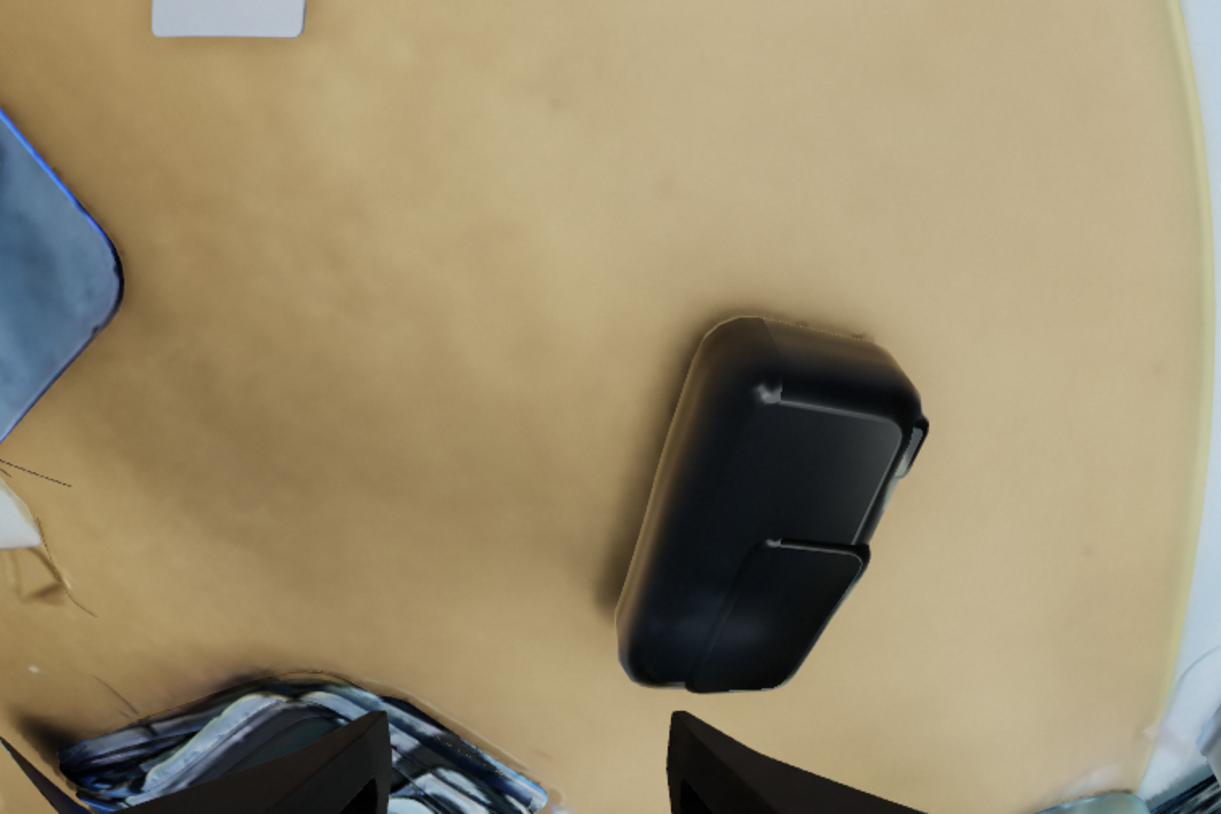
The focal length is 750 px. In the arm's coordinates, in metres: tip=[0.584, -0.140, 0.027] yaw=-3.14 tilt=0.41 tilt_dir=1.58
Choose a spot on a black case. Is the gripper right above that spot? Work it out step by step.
Black case: pixel (716, 574)
Where the gripper would land: (531, 486)
Error right in the picture ≈ 0.045 m
Error up in the picture ≈ -0.003 m
Picture right, in the arm's axes = (cos(yaw), sin(yaw)) = (cos(-3.14), sin(-3.14)) = (-1.000, -0.002)
Picture up, in the arm's axes = (-sin(yaw), cos(yaw)) = (0.002, -1.000)
Move = error right × picture right + error up × picture up = 0.045 × (-1.000, -0.002) + (-0.003) × (0.002, -1.000) = (-0.045, 0.003) m
Target = tip + move = (0.584, -0.140) + (-0.045, 0.003) = (0.539, -0.137) m
Length of the move = √((-0.045)² + 0.003²) = 0.045 m
Lined up (within 0.02 m)? 0.045 ≥ 0.02, so no
